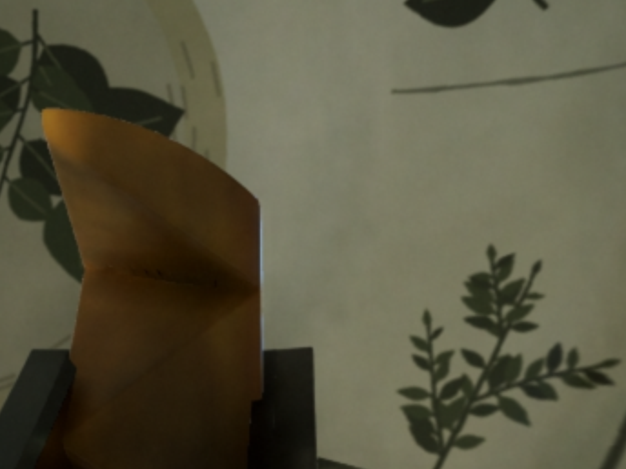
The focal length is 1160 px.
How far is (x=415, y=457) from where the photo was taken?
8.10 inches

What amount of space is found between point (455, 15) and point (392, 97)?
20 mm

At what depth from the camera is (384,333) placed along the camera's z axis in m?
0.22

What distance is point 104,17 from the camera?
251mm

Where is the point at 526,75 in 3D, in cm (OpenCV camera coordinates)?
(4.0, -3.0, 21.9)

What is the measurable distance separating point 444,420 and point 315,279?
0.04 metres

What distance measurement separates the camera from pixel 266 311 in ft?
0.77

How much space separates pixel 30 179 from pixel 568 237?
4.44 inches

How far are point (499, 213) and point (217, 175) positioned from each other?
9.8 cm

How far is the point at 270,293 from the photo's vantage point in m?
0.24

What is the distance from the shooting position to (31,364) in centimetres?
13.8

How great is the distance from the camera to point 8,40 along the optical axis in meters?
0.25

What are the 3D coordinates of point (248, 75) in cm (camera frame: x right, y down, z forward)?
(-1.4, -3.3, 24.7)

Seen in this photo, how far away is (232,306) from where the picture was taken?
5.12 inches

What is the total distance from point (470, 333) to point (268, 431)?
0.09m

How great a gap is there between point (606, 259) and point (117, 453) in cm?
10.0

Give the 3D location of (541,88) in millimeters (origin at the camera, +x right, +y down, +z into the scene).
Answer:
(42, -27, 216)

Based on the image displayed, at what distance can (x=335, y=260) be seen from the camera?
23.4 cm
